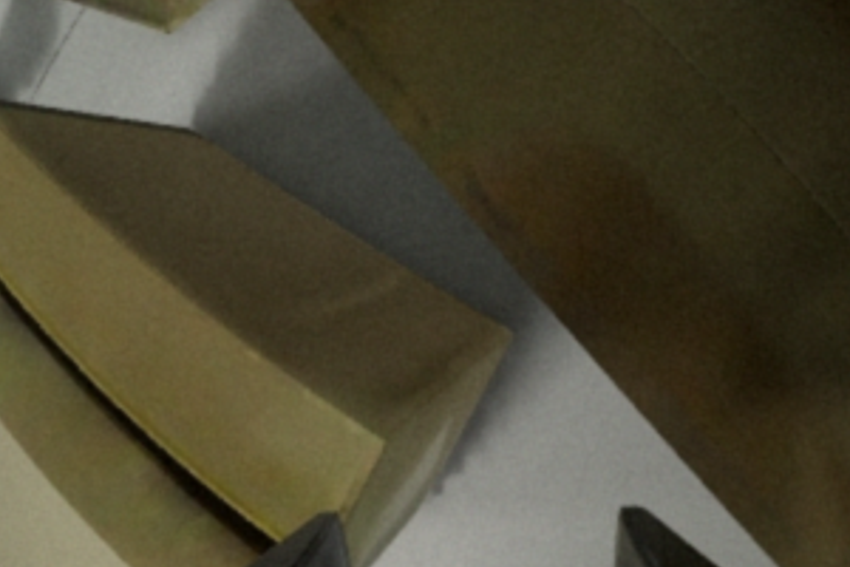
(1) Determine the left-right offset of the cardboard box at (x=205, y=333) from the fingertips.
Solution: 0.071 meters to the left.
(2) Determine the left-right offset of the spot at (x=658, y=426) from the fingertips.
Solution: 0.035 meters to the right.
(3) Tell me how far the end effector's fingertips are from the spot at (x=466, y=180).
Solution: 0.070 meters.
(4) Measured only along the gripper's pointing direction, how far away from the fingertips is the cardboard box at (x=205, y=333)?
Solution: 0.068 meters.
(5) Report the distance the spot at (x=658, y=426) lies ahead of the fingertips along the gripper's heading.
Solution: 0.028 meters.
(6) How much up-down offset separates the cardboard box at (x=205, y=333) from the TCP's approach line in the tool frame?
Solution: 0.005 meters up.
